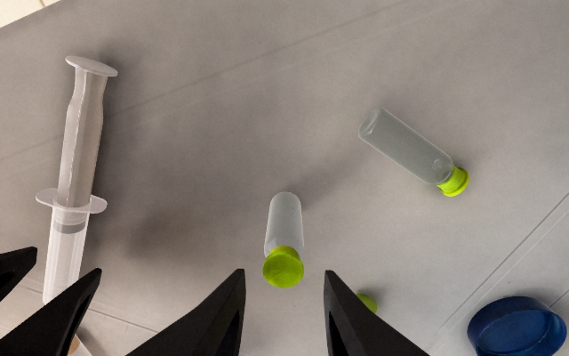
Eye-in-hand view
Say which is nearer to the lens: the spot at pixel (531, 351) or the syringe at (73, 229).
The syringe at (73, 229)
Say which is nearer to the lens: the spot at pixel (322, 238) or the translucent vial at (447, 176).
The translucent vial at (447, 176)
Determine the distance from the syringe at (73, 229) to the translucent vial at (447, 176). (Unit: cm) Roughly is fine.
21 cm
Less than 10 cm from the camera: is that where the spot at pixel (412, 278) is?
No
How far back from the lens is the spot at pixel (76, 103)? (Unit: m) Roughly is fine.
0.14 m
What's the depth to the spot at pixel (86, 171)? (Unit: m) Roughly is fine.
0.16 m
